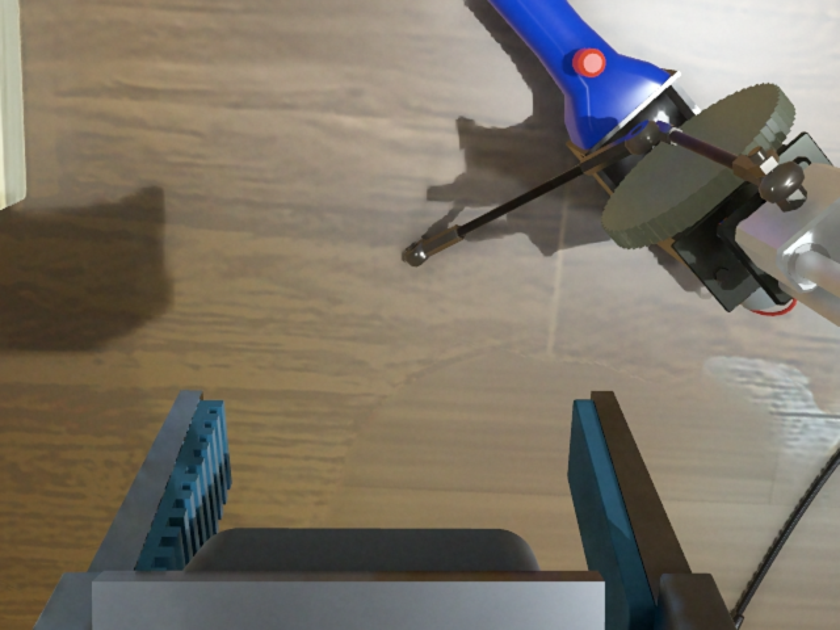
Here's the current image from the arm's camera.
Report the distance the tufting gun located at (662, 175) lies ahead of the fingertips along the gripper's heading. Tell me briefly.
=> Something like 25cm.
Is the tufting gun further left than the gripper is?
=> no
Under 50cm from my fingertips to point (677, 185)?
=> yes
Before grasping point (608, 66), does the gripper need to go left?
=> no
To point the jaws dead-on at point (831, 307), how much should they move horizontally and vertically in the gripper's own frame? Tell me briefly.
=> It's 13cm to the right and 4cm down.
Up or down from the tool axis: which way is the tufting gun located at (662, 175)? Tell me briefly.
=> You'd move down.
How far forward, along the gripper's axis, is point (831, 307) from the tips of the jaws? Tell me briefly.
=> Close to 13cm.
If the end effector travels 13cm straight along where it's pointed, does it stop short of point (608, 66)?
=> yes
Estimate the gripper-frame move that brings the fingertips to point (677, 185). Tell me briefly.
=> Move the gripper 10cm to the right, 3cm down and 23cm forward.
